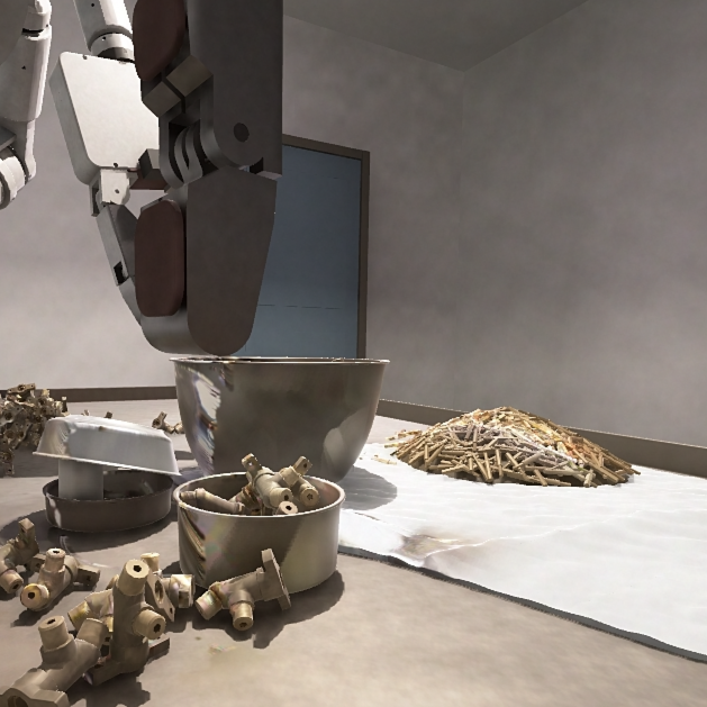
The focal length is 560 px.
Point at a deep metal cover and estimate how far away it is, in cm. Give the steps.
Position in the image: (100, 442)
Opposite edges: (42, 432), (174, 452)
Size in pixels = sqrt((174 - 42)**2 + (452 - 432)**2) = 134 px
True size ~ 9.1 cm
Distance = focal length * true size / size in pixels = 560 * 9.1 / 134 = 38.0 cm
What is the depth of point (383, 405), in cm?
104.2
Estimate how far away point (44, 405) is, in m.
0.72
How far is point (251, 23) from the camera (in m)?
0.15
